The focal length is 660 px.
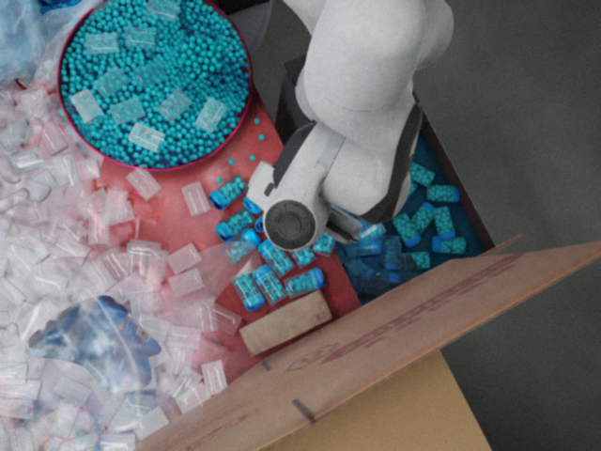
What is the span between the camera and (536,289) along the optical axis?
0.669 metres

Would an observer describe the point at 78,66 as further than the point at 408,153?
Yes

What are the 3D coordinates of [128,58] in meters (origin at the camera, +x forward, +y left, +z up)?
(1.180, 0.308, 0.298)

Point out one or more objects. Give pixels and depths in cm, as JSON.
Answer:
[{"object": "brown cardboard box", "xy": [402, 323], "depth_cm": 87.0}, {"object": "loose clear tube", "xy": [222, 318], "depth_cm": 114.0}, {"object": "beige rectangular block", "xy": [304, 307], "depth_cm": 114.1}]

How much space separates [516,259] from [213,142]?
0.561m

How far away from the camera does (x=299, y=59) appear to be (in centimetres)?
124.4

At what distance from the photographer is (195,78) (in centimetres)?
121.2

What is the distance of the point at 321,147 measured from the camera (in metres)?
0.884

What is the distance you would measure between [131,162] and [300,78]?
13.47 inches

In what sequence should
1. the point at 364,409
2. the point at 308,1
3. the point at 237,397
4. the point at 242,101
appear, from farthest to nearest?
1. the point at 242,101
2. the point at 237,397
3. the point at 308,1
4. the point at 364,409

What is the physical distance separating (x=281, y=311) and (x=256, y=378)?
0.491 feet

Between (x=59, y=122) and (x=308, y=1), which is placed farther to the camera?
(x=59, y=122)

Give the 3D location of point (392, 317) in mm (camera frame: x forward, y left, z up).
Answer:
(953, -134, -132)

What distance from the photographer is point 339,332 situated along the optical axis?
105.0cm

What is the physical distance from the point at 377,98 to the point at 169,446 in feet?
1.738

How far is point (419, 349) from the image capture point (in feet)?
2.174

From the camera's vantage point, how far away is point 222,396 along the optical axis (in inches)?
41.25

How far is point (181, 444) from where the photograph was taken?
0.833 metres
